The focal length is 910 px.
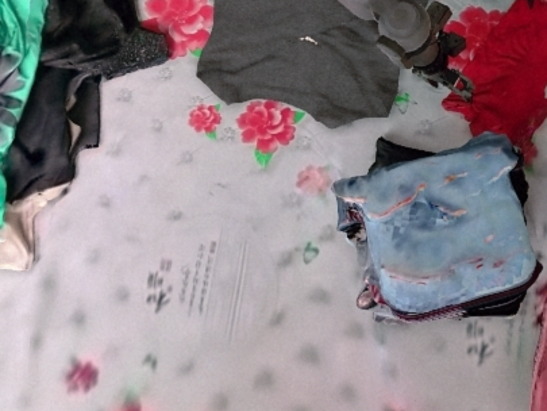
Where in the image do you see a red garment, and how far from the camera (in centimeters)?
[520,52], 190.0 centimeters

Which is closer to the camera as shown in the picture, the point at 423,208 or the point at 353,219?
the point at 423,208

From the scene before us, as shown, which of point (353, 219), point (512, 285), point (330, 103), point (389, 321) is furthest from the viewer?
point (330, 103)

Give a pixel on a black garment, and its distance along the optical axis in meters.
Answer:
(77, 10), 2.103 meters

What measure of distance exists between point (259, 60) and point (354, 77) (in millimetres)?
223

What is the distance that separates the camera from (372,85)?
196.2 cm

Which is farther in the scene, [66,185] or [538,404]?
[66,185]

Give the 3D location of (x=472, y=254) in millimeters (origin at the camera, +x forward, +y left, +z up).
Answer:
(1542, -340, -85)

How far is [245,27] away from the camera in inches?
81.17

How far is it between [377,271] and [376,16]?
1.570ft

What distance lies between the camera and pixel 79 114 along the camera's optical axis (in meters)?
2.121

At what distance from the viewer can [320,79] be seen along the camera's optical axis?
2.004 m

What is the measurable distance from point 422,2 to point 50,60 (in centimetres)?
84.2

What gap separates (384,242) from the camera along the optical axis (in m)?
1.585

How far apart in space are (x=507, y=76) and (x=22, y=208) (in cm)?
112.2

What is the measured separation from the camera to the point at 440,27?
5.589ft

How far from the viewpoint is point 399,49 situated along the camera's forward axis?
1627 mm

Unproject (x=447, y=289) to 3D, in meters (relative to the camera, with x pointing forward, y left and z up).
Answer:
(1.541, -0.298, -0.144)

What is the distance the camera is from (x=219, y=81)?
6.740 ft
